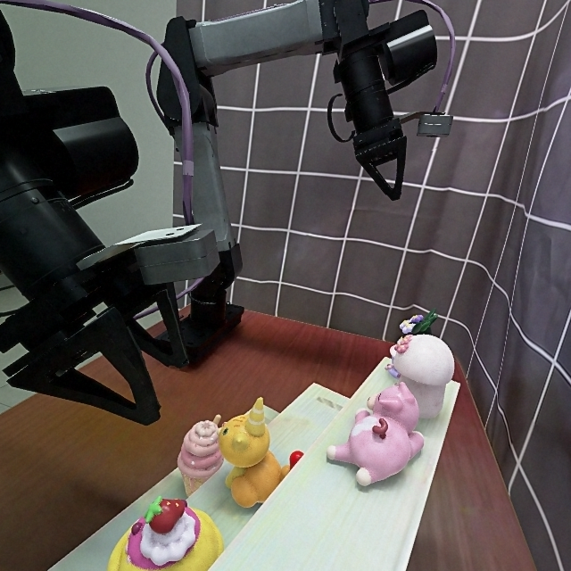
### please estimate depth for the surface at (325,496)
About 17.4 cm

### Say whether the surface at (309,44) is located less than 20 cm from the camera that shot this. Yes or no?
No

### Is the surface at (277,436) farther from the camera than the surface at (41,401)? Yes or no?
No

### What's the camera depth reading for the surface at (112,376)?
About 52.2 cm

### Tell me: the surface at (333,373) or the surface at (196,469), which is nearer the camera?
The surface at (196,469)

